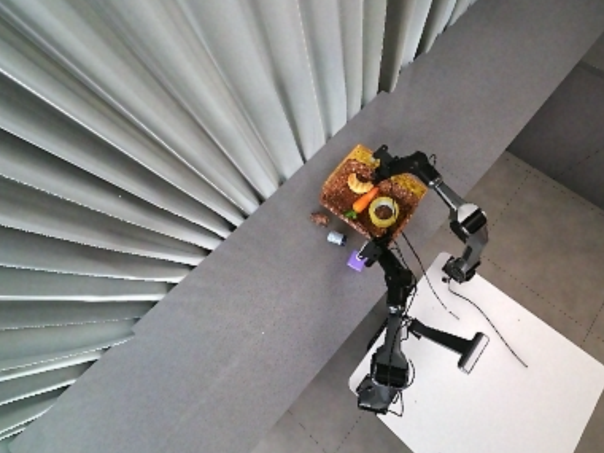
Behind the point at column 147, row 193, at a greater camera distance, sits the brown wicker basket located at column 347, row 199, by 350 mm.
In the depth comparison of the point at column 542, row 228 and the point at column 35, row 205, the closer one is the point at column 35, row 205.
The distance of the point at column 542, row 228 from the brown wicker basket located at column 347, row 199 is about 1704 mm.
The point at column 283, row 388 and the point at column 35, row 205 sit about 905 mm from each other.
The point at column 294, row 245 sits 1174 mm from the camera.
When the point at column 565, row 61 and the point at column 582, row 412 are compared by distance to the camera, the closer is the point at column 582, row 412.
